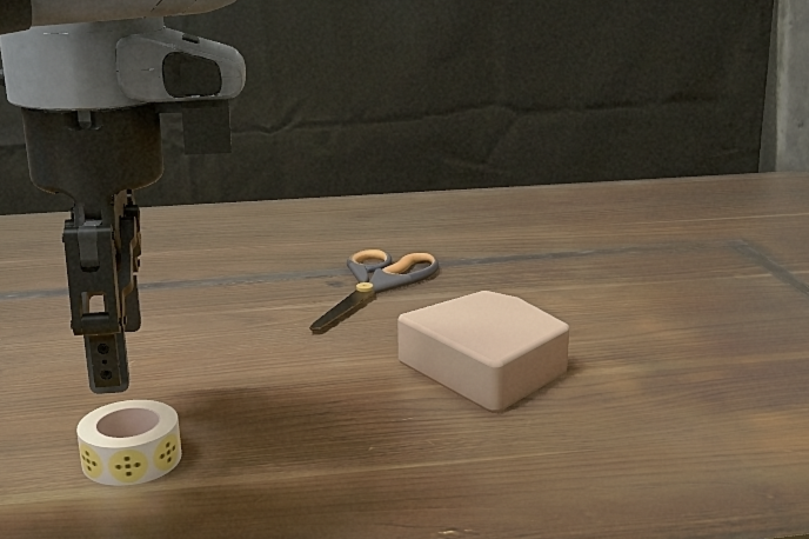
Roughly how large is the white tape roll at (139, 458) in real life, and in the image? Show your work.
Real size ≈ 6.2 cm
Endpoints: (80, 449), (179, 435)
Apparent size = √((179 − 80)² + (449 − 435)²) = 100 px
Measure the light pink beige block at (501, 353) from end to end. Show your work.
Real size ≈ 11.6 cm
Endpoints: (419, 308), (552, 381)
Apparent size = √((552 − 419)² + (381 − 308)²) = 152 px
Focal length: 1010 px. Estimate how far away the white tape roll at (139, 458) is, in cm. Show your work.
Depth = focal length × real size ÷ apparent size = 1010 × 6.2 ÷ 100 = 62.6 cm
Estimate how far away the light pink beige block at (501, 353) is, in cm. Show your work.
Depth = focal length × real size ÷ apparent size = 1010 × 11.6 ÷ 152 = 77.1 cm
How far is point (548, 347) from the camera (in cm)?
73.9
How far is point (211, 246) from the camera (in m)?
1.059
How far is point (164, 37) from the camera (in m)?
0.550
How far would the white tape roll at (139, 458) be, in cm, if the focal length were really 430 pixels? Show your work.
Depth = focal length × real size ÷ apparent size = 430 × 6.2 ÷ 100 = 26.7 cm
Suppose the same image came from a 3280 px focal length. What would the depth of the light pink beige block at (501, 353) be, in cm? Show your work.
Depth = focal length × real size ÷ apparent size = 3280 × 11.6 ÷ 152 = 250.3 cm
